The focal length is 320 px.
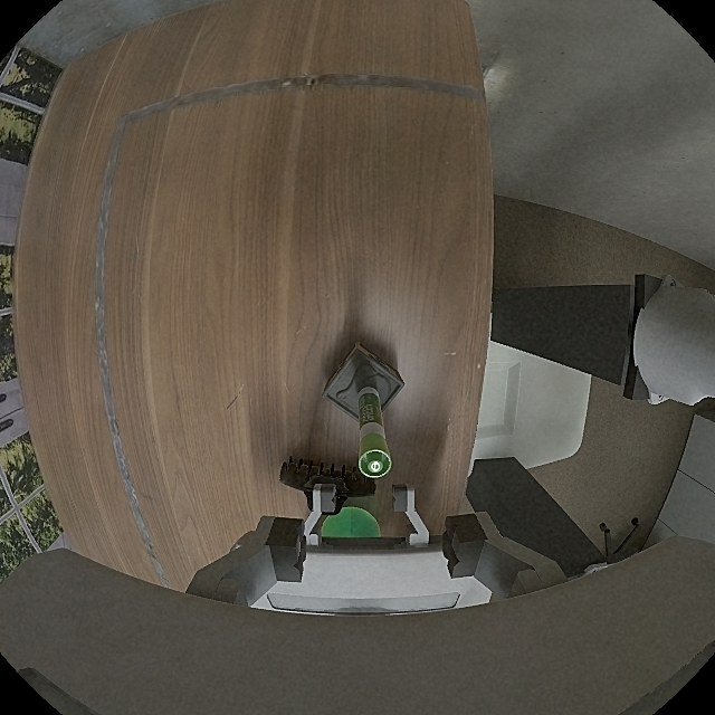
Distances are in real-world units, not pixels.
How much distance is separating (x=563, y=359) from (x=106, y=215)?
2.428 ft

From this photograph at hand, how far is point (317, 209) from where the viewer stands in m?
0.302

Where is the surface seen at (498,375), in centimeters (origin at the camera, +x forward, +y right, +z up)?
(87.3, 41.4, -5.4)

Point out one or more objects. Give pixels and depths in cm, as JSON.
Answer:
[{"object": "dark gray block", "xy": [351, 374], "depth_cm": 28.0}, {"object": "green marker cap", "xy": [370, 456], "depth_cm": 16.2}]

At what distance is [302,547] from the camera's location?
0.095m

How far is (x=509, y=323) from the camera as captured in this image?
70.5 centimetres

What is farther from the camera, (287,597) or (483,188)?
(483,188)

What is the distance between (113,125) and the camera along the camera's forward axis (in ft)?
0.892

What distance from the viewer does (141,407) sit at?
0.340m

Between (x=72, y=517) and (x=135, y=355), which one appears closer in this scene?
(x=135, y=355)

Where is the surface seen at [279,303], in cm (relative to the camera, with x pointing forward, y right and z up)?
(31.9, -8.0, 5.6)

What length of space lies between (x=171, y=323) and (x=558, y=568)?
1.266 feet

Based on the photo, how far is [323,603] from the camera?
186 millimetres

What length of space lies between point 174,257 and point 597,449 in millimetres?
1833

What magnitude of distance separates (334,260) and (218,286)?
0.420ft

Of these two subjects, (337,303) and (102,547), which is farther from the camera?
(102,547)

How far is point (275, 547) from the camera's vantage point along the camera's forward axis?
0.272ft

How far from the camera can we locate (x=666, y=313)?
0.863 ft
